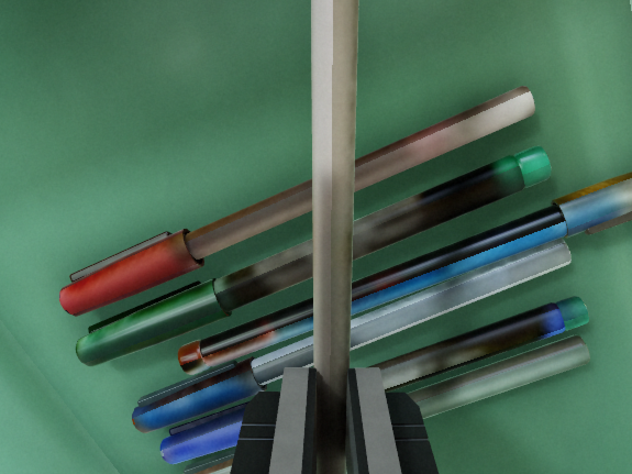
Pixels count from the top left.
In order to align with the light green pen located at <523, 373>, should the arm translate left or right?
Pretty sure it's right.
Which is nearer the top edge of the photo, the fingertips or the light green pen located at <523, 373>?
The light green pen located at <523, 373> is closer to the top edge than the fingertips.
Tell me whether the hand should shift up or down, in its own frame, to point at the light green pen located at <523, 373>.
To aim directly at the light green pen located at <523, 373>, the end effector must shift, in its own frame, down.
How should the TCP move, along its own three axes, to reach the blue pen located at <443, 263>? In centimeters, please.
Measured from the fingertips in the tool frame, the blue pen located at <443, 263> lies 3.2 centimeters right, 1.6 centimeters up and 5.2 centimeters forward.
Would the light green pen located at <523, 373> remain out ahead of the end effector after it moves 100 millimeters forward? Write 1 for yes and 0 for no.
0
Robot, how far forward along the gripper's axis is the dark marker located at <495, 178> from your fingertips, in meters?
Approximately 0.052 meters.
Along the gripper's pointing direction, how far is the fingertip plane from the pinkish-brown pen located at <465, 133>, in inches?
The pinkish-brown pen located at <465, 133> is 2.1 inches ahead.
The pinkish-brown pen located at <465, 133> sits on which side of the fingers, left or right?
Hmm, right.
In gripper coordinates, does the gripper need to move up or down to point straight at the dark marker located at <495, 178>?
For pointing at the dark marker located at <495, 178>, the required vertical shift in gripper coordinates is up.
